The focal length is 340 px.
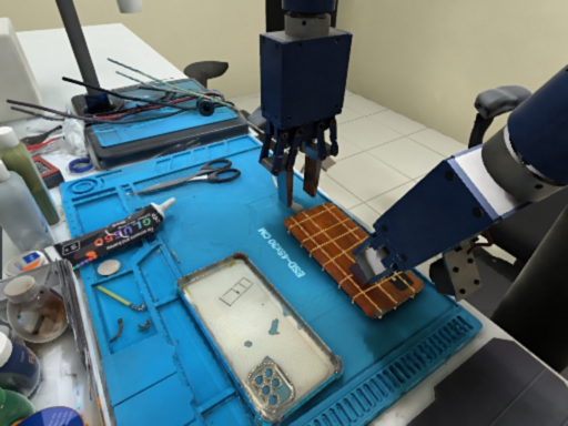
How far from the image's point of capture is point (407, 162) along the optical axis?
217.8 centimetres

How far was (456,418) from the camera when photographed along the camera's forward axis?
26.2 centimetres

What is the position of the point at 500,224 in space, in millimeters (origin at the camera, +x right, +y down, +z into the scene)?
(611, 33, 962)

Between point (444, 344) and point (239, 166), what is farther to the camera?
point (239, 166)

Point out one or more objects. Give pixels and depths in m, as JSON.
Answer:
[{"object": "phone case", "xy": [282, 378], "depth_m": 0.281}, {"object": "black glue tube", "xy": [92, 250], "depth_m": 0.380}, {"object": "wood textured phone", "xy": [348, 240], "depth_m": 0.398}]

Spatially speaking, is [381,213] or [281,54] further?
[381,213]

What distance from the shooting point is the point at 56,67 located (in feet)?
3.075

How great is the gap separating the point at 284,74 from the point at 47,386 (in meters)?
0.330

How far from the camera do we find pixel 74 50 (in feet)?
1.917

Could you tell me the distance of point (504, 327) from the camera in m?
0.721

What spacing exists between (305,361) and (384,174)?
1.897 m

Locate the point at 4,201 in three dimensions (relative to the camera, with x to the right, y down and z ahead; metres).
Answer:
(-0.279, -0.012, 0.341)

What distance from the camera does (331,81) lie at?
34.5cm

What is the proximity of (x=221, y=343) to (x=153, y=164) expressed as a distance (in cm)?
33.7

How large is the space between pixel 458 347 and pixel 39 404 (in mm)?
351

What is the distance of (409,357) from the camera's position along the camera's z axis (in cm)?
30.0

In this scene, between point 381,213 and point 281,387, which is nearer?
point 281,387

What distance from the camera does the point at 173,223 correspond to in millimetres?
434
